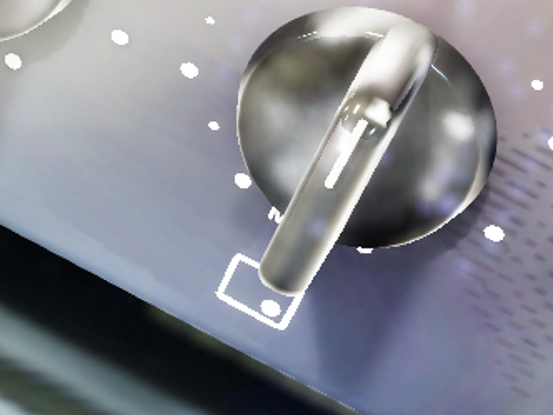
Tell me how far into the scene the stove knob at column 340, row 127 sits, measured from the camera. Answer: about 54.2 cm
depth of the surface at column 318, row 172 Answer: about 54.8 cm
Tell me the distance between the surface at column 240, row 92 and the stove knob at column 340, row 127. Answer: about 3.5 cm
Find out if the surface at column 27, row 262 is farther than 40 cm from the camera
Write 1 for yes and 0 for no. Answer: 1
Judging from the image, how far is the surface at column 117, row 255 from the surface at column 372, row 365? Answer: about 5.1 cm
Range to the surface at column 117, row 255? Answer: about 61.0 cm
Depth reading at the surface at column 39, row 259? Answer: about 69.1 cm
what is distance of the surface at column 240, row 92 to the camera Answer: about 57.1 cm
